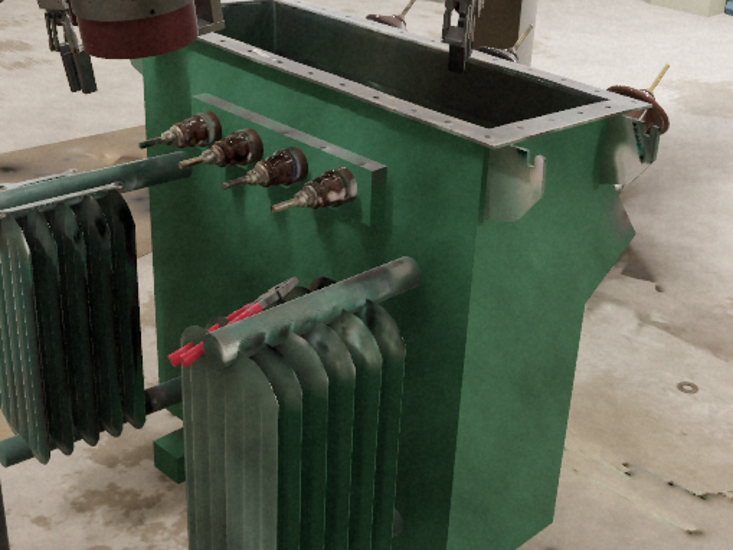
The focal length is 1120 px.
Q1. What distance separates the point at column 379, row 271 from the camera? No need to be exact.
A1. 155 cm

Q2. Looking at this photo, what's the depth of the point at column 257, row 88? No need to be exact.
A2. 173 cm

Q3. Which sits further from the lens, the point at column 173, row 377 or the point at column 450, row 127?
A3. The point at column 173, row 377

